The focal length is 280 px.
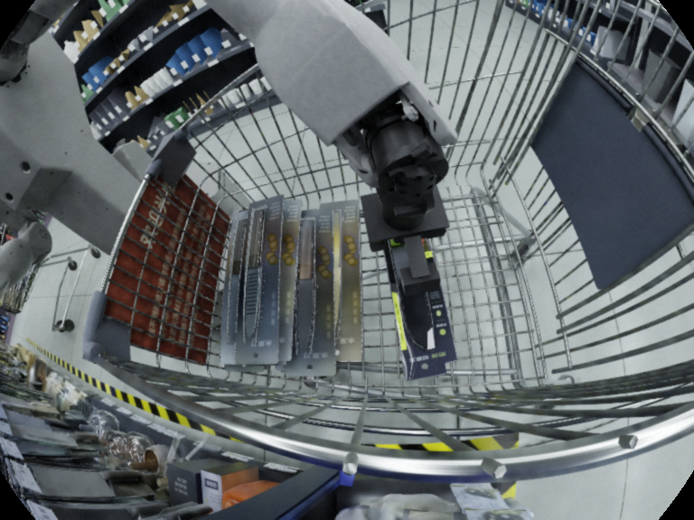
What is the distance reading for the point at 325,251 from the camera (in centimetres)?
46.5

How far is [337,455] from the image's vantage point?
0.062m

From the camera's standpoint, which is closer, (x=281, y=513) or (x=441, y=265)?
(x=281, y=513)

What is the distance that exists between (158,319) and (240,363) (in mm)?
136

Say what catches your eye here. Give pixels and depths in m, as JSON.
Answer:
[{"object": "grey knife packet", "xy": [321, 284], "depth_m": 0.437}]

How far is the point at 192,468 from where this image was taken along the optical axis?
489 mm

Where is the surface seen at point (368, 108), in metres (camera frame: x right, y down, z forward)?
(0.016, -0.113, 0.187)

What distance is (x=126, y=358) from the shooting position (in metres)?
0.245

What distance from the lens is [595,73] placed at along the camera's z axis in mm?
173

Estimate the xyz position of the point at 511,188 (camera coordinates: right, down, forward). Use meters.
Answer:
(0.647, -0.283, 0.948)

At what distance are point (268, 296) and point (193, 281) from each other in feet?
0.466

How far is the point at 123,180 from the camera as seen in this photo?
0.569 m

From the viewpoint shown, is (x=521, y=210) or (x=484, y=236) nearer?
(x=484, y=236)

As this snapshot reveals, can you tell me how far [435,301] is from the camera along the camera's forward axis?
40.1 cm

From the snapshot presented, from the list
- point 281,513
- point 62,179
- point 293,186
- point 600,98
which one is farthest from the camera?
point 293,186

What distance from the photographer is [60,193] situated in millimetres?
407

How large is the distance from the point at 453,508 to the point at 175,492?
26.63 inches

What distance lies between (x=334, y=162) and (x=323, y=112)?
111.4cm
